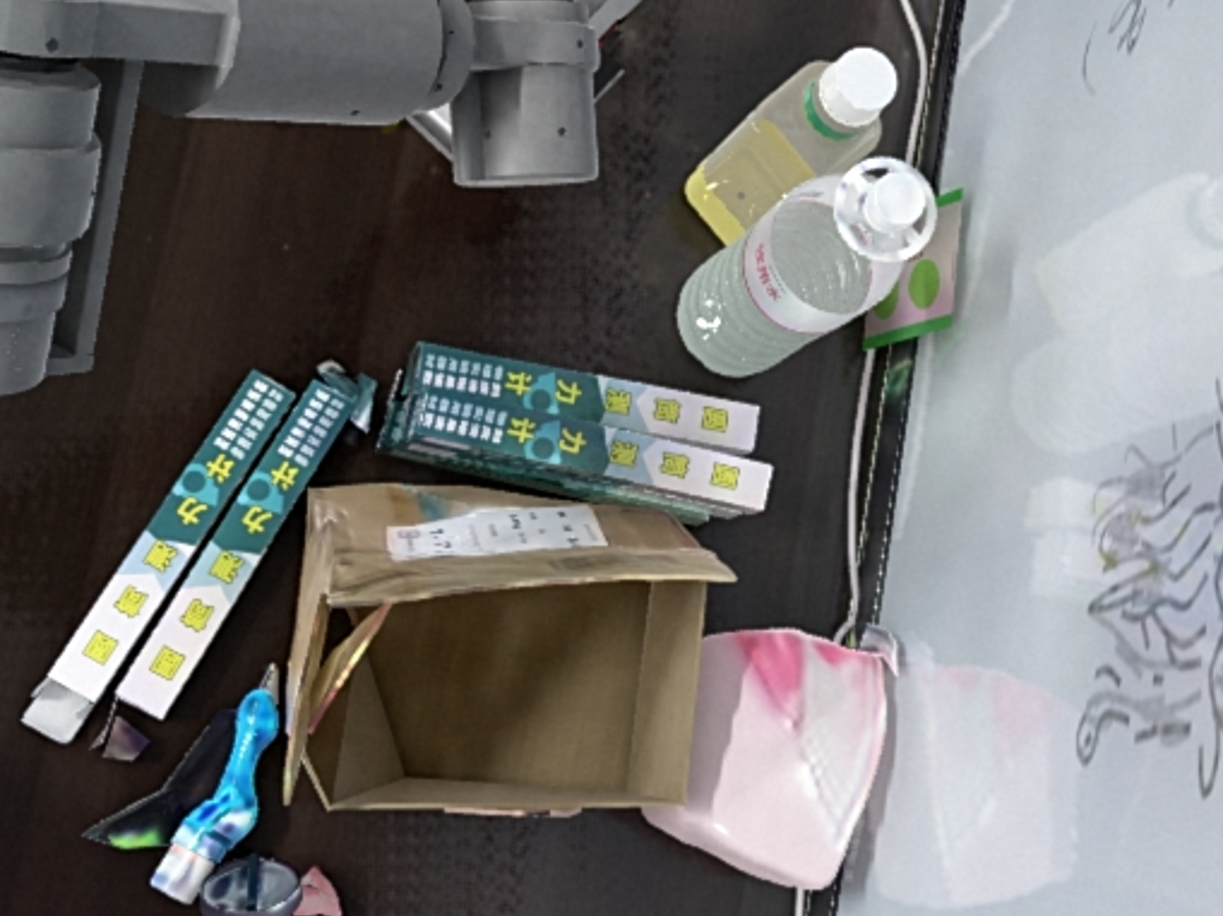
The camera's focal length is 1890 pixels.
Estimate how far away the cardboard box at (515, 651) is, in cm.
112.5
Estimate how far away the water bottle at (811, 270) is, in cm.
112.6
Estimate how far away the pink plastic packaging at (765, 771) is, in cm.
119.5
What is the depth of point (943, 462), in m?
1.230
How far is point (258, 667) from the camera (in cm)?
116.9
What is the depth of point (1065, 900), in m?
0.945
